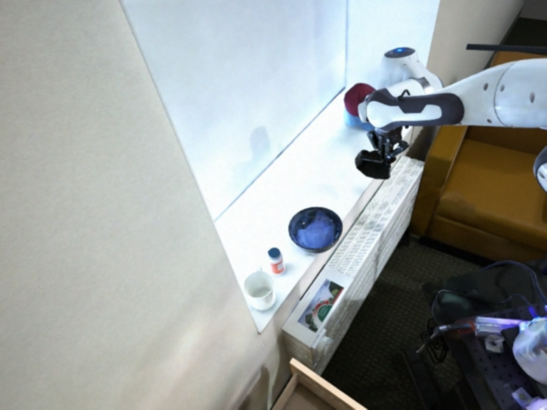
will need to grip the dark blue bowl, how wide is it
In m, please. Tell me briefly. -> I'd estimate 0.184 meters.
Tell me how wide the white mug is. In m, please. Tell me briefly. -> 0.117 meters
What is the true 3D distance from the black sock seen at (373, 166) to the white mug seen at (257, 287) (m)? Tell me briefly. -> It comes to 0.554 meters.
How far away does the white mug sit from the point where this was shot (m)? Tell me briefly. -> About 1.117 meters from the camera.
